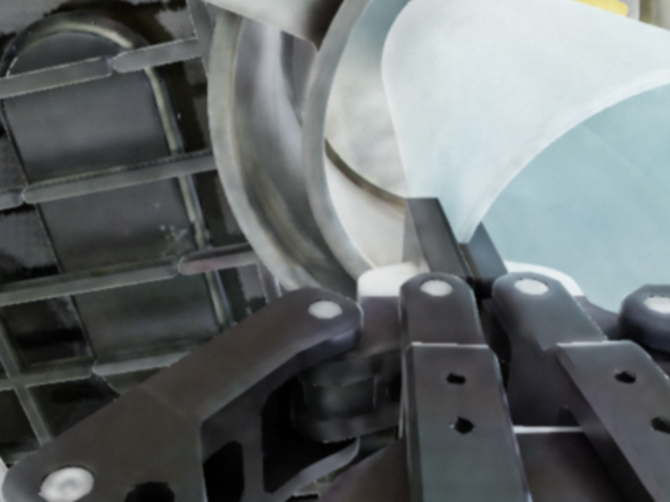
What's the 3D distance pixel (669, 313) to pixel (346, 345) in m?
Taking depth into account, pixel (669, 313) and pixel (346, 345) are 0.048 metres apart.
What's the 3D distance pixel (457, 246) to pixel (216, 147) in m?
Taking depth into account, pixel (457, 246) and pixel (216, 147) are 0.117 metres apart.
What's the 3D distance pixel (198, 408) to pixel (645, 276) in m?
Taking depth into account, pixel (198, 408) and pixel (645, 276) are 0.151 metres apart.
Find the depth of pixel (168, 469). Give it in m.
As far as I can tell, pixel (168, 469) is 0.089 metres from the camera.
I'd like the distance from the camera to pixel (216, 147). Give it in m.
The depth of pixel (216, 147) is 0.242 metres.
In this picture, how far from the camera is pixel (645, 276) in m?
The estimated depth of pixel (645, 276) from the camera is 0.212 metres.
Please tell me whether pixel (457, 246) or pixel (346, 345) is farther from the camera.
Of pixel (457, 246) and pixel (346, 345), the one with the larger depth is pixel (457, 246).
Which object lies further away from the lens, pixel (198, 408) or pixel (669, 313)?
When pixel (198, 408) and pixel (669, 313) are compared by camera distance, the farther is pixel (669, 313).
